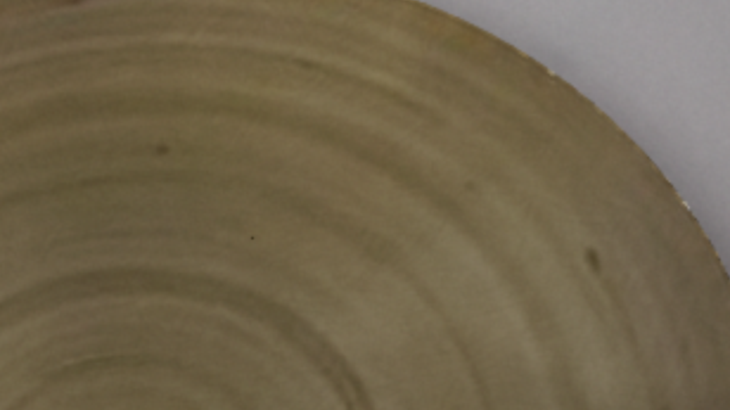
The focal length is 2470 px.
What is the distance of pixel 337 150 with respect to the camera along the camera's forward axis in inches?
25.38

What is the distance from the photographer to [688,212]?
0.615 meters

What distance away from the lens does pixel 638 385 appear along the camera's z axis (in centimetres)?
59.9

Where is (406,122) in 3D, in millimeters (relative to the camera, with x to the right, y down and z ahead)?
(11, -22, 644)

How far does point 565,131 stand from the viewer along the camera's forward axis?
634 millimetres

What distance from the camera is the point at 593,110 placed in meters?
0.633

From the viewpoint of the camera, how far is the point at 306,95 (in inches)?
25.64

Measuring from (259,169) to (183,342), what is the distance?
5.1cm

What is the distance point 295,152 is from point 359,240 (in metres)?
0.031

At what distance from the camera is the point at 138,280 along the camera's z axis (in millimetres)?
636

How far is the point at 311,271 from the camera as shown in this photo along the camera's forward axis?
63.3 centimetres

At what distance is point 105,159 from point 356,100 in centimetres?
6.8

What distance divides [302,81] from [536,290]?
0.087m

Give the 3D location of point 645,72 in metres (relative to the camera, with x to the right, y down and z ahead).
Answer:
(0.075, -0.036, 0.667)

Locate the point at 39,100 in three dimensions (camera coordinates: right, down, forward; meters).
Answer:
(-0.087, -0.028, 0.656)

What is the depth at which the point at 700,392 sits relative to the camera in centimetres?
59.4
